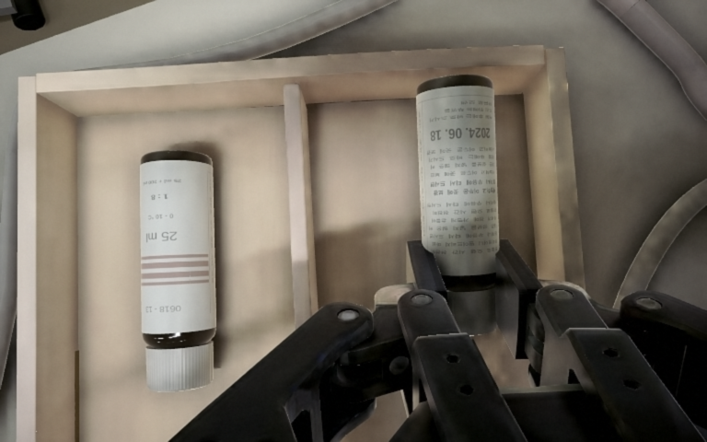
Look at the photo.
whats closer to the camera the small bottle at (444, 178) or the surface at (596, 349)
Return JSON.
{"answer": "surface at (596, 349)"}
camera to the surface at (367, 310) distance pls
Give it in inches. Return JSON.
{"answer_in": 4.8}
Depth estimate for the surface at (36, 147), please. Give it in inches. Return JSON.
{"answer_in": 6.7}
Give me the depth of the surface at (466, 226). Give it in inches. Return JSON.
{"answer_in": 6.0}
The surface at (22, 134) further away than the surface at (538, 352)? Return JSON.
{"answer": true}
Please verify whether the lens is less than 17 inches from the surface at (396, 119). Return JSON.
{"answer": true}
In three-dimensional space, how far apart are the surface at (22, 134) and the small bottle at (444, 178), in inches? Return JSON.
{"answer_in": 5.4}
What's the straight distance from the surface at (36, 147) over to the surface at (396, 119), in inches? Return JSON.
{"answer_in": 4.8}
